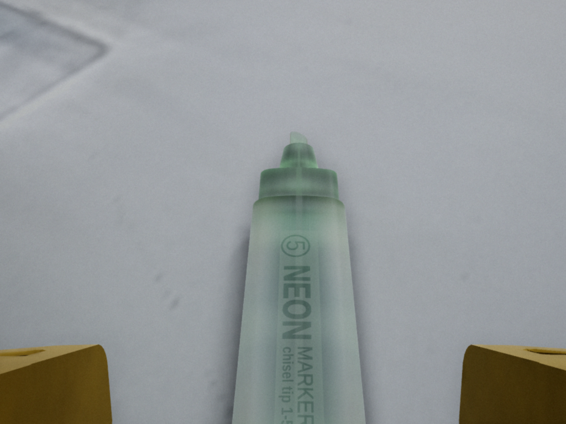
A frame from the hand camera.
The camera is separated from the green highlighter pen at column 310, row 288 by 0.116m.
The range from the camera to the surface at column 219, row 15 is 0.224m.
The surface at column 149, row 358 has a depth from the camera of 0.121m.
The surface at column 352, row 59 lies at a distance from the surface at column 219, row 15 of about 0.062m.
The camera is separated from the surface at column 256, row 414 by 0.098m.
